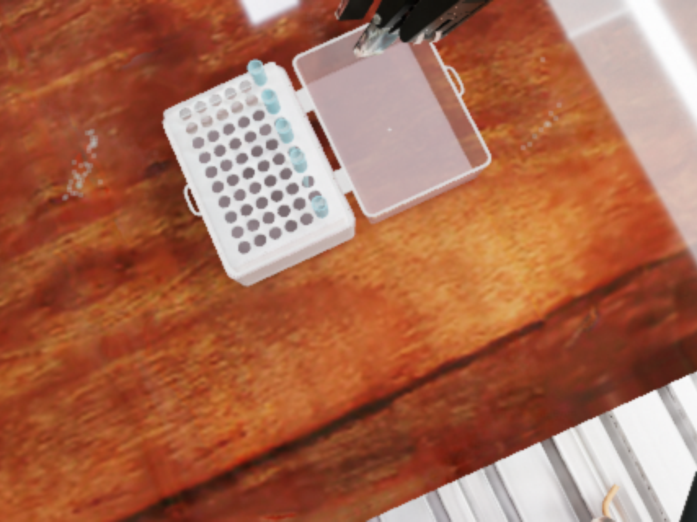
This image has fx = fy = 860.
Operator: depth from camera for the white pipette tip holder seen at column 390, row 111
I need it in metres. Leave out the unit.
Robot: 0.593
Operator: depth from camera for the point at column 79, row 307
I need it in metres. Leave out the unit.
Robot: 0.581
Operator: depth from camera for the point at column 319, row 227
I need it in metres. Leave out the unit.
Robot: 0.524
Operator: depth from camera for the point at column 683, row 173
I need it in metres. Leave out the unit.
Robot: 0.576
